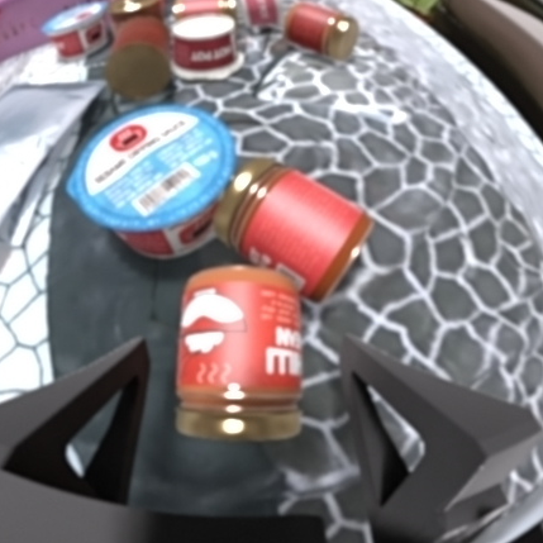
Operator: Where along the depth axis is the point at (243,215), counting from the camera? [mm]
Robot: 133
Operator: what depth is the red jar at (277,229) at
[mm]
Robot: 127
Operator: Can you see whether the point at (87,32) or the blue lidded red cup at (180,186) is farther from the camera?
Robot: point at (87,32)
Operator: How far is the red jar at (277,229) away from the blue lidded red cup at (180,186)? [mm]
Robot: 46
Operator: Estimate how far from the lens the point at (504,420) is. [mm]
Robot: 45
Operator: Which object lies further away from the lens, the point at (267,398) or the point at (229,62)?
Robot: point at (229,62)
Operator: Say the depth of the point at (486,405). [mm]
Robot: 52
